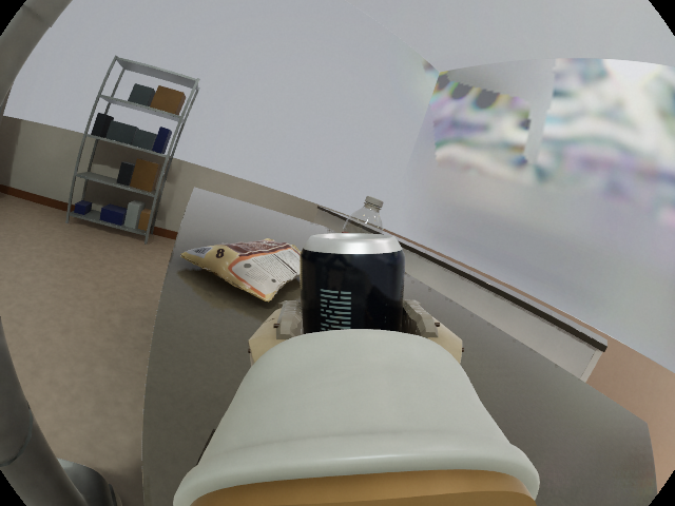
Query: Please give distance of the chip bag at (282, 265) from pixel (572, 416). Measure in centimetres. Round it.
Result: 61cm
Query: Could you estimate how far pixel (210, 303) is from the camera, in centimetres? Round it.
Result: 33cm
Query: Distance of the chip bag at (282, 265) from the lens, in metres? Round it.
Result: 0.49m
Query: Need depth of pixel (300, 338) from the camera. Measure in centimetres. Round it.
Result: 7cm
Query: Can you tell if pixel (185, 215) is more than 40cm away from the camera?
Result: Yes
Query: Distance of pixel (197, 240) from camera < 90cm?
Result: Yes
